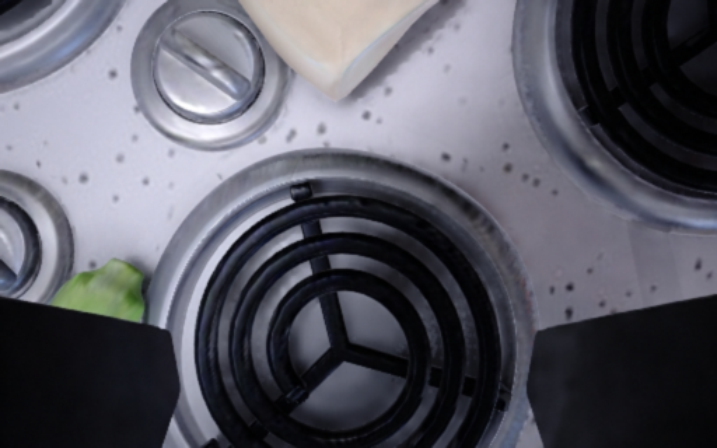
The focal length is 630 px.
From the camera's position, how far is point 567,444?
75mm

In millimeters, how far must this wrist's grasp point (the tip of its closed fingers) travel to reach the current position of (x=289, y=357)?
111

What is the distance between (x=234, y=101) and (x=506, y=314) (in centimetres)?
11.4

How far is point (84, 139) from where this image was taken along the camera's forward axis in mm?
213

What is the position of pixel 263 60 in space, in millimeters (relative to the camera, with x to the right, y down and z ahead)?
(-31, -54, 209)

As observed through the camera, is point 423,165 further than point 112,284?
Yes

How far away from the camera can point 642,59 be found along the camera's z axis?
8.36 inches

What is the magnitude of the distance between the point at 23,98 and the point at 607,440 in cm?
21.3

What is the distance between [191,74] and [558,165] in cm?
12.7

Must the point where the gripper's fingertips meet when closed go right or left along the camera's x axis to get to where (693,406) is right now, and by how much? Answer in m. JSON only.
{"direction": "right", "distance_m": 0.027}

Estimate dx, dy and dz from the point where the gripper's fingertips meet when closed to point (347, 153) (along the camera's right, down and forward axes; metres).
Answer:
(-0.003, -0.043, 0.118)

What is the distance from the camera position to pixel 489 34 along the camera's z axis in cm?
21.6

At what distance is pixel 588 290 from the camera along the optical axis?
0.714 feet

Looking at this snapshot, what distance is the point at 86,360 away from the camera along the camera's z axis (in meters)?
0.062

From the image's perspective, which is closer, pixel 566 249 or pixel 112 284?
pixel 112 284

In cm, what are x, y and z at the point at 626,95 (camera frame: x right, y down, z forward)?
(8.6, -4.1, 20.2)

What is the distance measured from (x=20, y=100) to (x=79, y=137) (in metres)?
0.023

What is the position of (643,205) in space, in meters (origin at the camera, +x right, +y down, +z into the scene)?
(0.095, -0.006, 0.209)

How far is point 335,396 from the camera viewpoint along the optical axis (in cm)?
21.1

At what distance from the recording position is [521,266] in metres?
0.210

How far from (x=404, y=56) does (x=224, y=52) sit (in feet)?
0.198

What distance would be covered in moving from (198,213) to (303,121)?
47 mm

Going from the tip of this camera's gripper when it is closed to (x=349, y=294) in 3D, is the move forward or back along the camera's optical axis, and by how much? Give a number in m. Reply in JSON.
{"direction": "forward", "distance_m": 0.120}

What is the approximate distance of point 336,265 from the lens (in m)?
0.211
